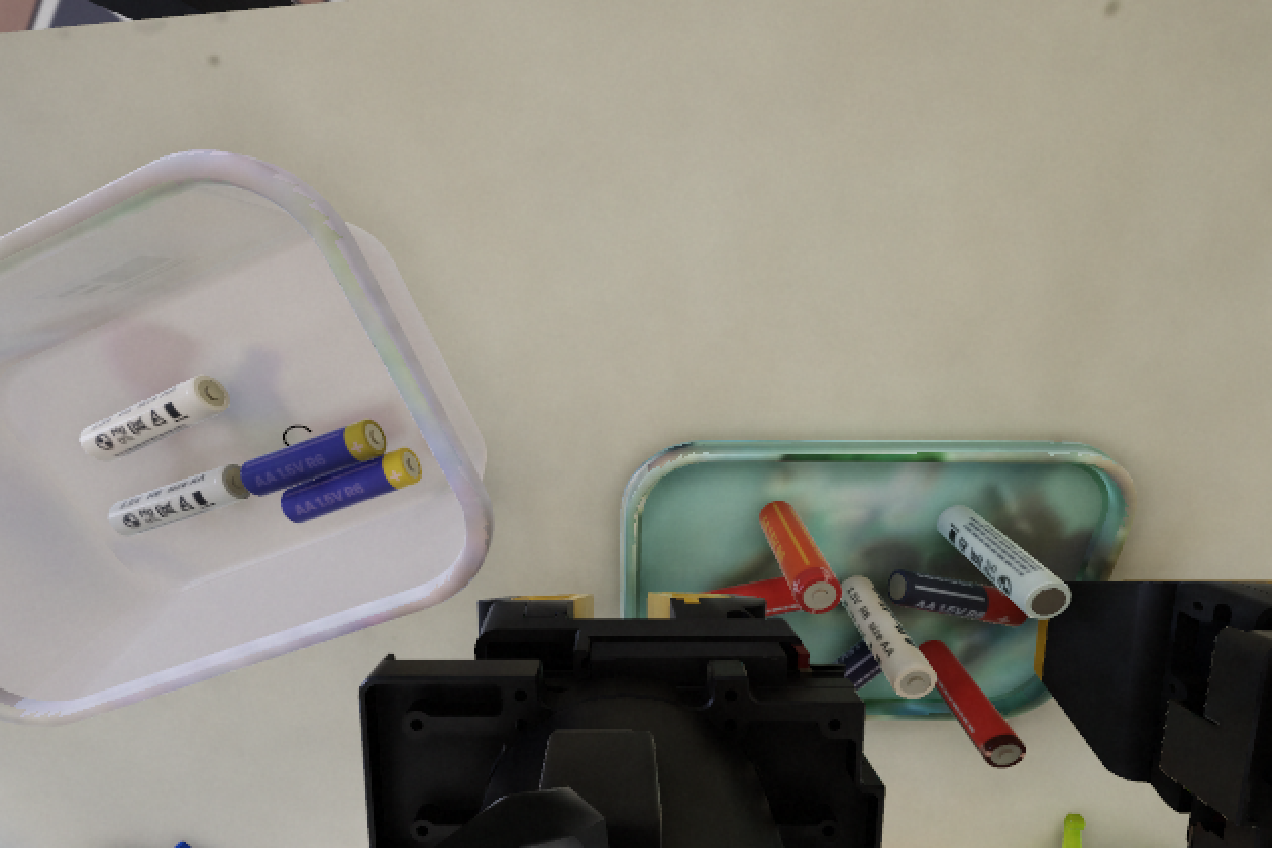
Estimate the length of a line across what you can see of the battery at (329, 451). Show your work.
True span: about 5.1 cm
Edges: (242, 482), (383, 433)
Apparent span = sqrt((383 - 242)^2 + (482 - 433)^2) = 149 px
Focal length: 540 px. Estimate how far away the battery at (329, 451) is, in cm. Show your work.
Distance from the camera = focal length * true span / apparent span = 540 * 5.1 / 149 = 18.5 cm
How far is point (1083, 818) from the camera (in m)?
0.261
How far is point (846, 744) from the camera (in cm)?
10.8
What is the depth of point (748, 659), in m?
0.109
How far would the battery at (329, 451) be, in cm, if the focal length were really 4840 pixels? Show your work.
Distance from the camera = focal length * true span / apparent span = 4840 * 5.1 / 149 = 165.7 cm
